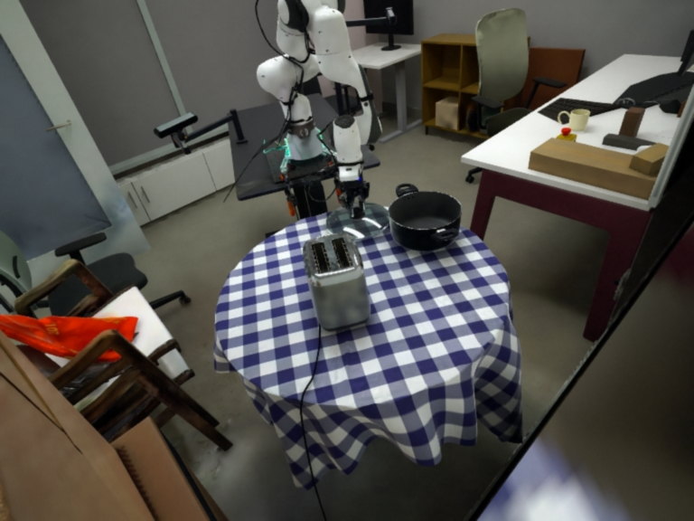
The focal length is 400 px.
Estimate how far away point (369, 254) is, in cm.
137.1
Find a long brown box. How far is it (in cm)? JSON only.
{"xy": [607, 165], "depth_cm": 148.3}
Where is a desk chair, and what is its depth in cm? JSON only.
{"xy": [486, 65], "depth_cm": 277.5}
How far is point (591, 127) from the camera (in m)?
1.923
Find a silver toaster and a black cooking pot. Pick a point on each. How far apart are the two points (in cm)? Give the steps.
Silver toaster: pixel (334, 262), depth ≈ 105.6 cm
Black cooking pot: pixel (418, 221), depth ≈ 148.6 cm
Offset in the image plane ≈ 33.6 cm
Depth offset = 148.6 - 105.6 = 43.0 cm
Distance = √(offset in the image plane² + depth offset²) = √(33.6² + 43.0²) = 54.6 cm
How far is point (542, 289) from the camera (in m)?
2.157
